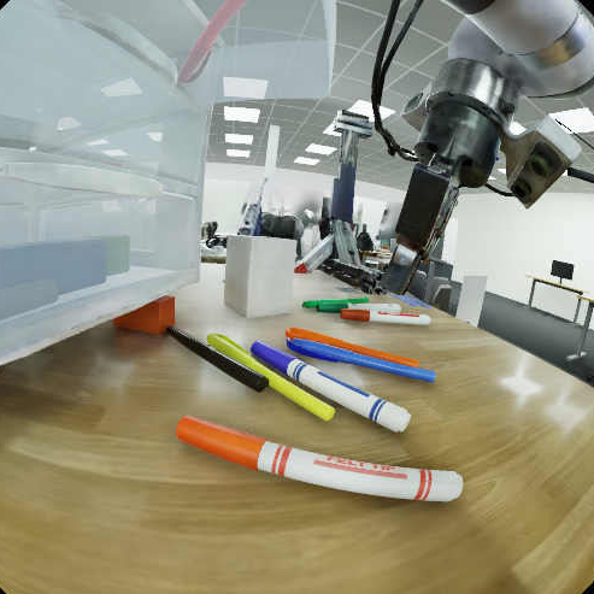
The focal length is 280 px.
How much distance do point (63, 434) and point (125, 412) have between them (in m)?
0.04

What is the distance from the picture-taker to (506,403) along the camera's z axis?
17.5 centimetres

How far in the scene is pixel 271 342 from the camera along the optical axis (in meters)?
0.27

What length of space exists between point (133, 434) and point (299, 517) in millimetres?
94

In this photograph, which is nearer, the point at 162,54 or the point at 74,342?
the point at 162,54

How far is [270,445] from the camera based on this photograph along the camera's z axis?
11.4 centimetres

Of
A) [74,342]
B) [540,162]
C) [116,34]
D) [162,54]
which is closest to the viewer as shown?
[116,34]

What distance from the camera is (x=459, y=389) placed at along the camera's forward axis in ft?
0.65

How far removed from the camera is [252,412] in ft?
0.52

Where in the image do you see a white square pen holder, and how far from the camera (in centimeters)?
(262,272), 32.7 centimeters

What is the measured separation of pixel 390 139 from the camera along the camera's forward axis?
0.24 metres

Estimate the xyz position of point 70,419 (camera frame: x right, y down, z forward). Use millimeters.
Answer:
(-129, 70, 115)

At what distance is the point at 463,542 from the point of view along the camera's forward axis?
0.07 m

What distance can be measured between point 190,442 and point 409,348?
0.24 meters

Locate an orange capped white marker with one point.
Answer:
[436,482]

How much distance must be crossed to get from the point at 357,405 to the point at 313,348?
0.287 feet

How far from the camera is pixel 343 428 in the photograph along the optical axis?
152 millimetres

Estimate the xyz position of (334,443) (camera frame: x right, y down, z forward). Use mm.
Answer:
(20, 79, 138)

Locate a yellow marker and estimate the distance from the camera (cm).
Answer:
[284, 384], 17.9 cm

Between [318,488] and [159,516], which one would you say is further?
[318,488]
